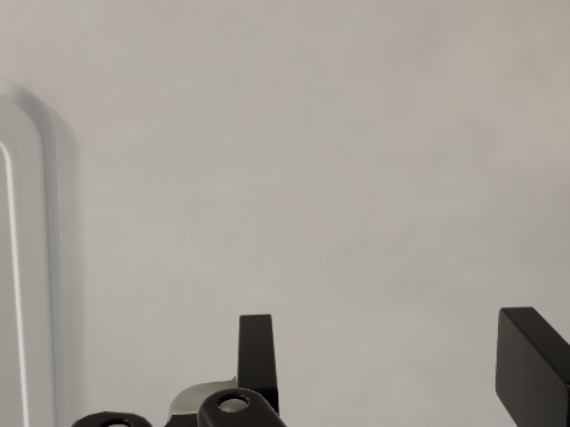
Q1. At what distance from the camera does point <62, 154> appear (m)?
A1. 0.291 metres

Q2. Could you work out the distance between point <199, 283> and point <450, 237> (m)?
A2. 0.109 metres

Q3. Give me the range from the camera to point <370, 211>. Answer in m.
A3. 0.309 metres

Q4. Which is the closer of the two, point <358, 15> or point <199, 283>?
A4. Point <358, 15>

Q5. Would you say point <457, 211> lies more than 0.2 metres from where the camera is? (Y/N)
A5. Y

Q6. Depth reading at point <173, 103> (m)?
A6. 0.284 metres

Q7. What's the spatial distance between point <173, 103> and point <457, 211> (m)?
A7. 0.124 metres

